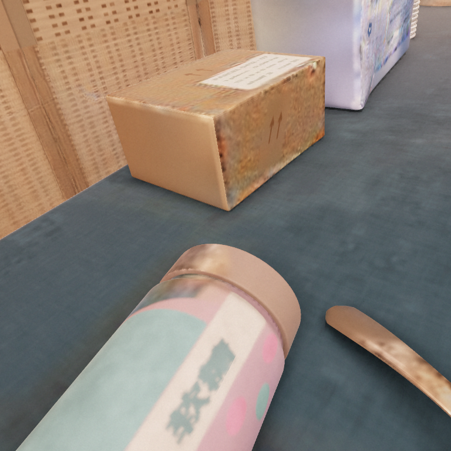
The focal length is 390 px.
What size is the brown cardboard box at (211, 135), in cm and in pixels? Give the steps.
Actual span ≈ 14.3 cm
Edge pixels: (129, 167), (324, 92)
Span in the image = √((324 - 129)² + (167 - 92)²) = 209 px
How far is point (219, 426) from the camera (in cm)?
8.7
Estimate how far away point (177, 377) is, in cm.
8.8
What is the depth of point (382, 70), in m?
0.37
